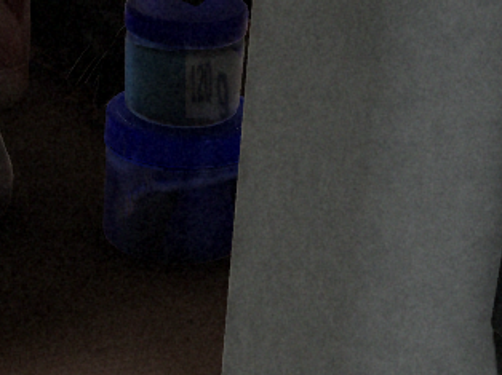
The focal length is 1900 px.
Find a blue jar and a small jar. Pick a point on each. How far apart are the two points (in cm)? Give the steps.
Blue jar: at (173, 217), depth ~ 91.3 cm
Small jar: at (154, 77), depth ~ 88.8 cm
Difference across the image ~ 6.4 cm
Depth difference = 91.3 - 88.8 = 2.5 cm
Straight-line distance = sqrt(difference across the image**2 + depth difference**2) = sqrt(6.4**2 + 2.5**2) = 6.9 cm
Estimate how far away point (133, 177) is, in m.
0.911
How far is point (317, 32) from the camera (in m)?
0.426
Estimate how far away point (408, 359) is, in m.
0.429
